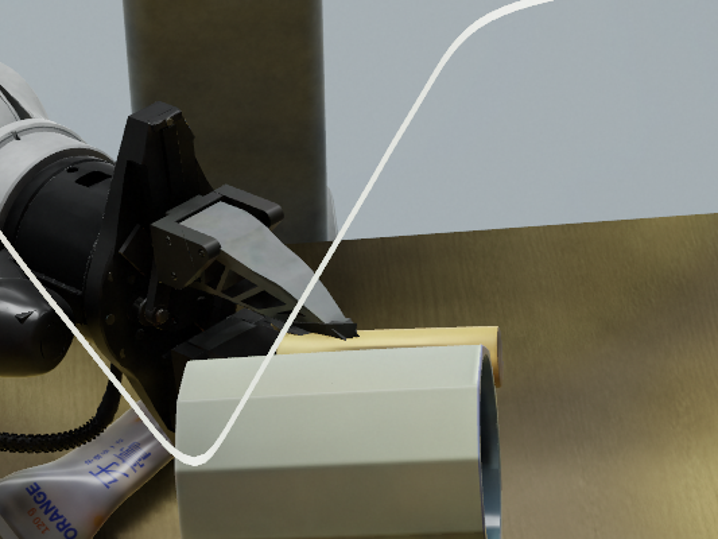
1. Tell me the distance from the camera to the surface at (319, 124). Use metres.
Around 1.62 meters.
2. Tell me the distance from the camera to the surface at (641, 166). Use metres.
Around 2.74 meters.
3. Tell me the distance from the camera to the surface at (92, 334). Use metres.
Around 1.21 meters.
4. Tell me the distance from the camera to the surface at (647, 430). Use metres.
Around 1.50 meters.
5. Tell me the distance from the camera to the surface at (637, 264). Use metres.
Around 1.58 meters.
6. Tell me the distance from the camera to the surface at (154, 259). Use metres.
Around 1.19 meters.
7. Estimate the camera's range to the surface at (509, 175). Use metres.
Around 2.73 meters.
